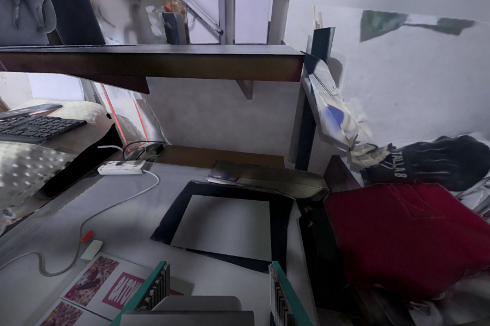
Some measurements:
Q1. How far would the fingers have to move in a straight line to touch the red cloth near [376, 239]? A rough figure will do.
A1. 33 cm

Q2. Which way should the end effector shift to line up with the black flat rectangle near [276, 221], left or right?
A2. right

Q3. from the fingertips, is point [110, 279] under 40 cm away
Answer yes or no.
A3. yes

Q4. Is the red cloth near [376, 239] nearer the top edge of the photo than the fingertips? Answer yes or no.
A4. yes

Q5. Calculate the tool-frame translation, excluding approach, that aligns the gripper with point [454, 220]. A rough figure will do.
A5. right: 38 cm, down: 1 cm

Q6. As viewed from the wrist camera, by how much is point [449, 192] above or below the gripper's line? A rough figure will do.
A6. up: 3 cm

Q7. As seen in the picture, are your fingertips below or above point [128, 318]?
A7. above

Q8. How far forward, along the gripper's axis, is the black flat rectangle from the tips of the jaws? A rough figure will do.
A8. 28 cm

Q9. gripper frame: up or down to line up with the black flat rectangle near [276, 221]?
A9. down

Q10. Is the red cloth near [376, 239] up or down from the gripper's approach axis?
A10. down

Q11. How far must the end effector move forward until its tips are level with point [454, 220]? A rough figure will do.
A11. 15 cm

